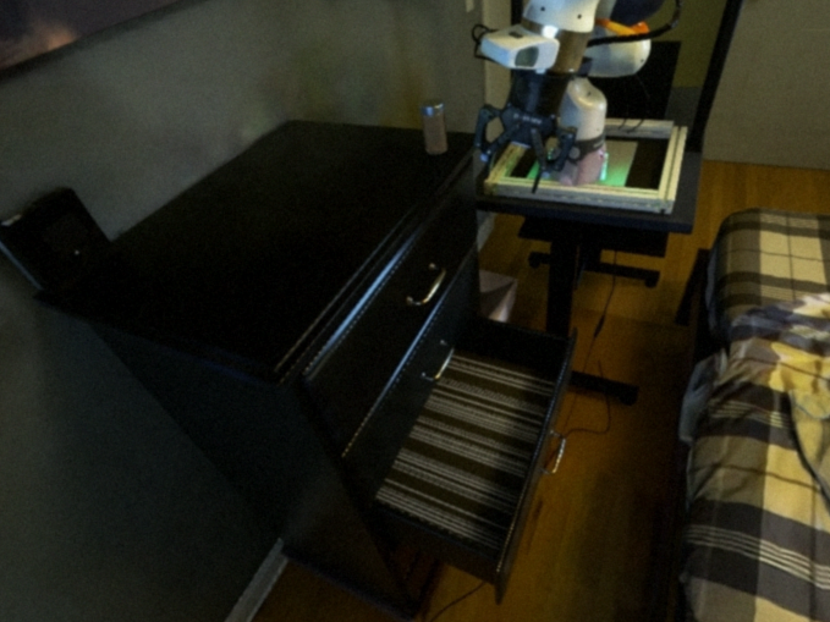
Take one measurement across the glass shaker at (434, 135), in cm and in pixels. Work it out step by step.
Physical span ≈ 7.2 cm
Edges: (432, 115), (437, 153)
Span in pixels = √((437 - 432)² + (153 - 115)²) = 38 px
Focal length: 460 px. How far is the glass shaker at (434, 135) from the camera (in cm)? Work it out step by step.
Distance from the camera = focal length × physical span / span in pixels = 460 × 7.2 / 38 = 87.2 cm
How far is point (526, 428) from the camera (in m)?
1.136
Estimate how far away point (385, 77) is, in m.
1.456
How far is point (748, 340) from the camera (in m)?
1.170
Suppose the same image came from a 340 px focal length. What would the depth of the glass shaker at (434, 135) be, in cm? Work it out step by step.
Distance from the camera = focal length × physical span / span in pixels = 340 × 7.2 / 38 = 64.4 cm
